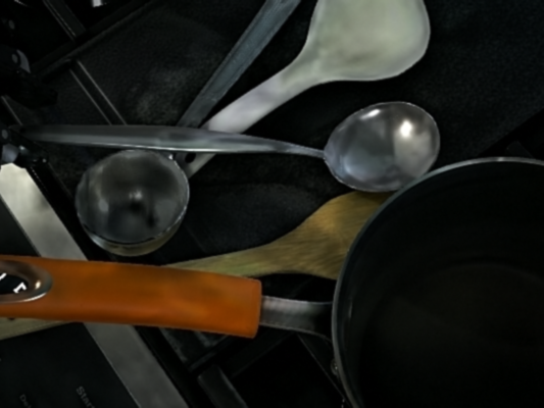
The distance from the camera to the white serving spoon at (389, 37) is 629 millimetres.
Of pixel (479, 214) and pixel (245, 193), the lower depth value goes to pixel (479, 214).
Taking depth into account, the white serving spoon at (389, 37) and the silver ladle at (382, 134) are 68 millimetres apart.
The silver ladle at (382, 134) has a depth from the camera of 611 millimetres.
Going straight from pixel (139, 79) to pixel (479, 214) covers 254 millimetres.
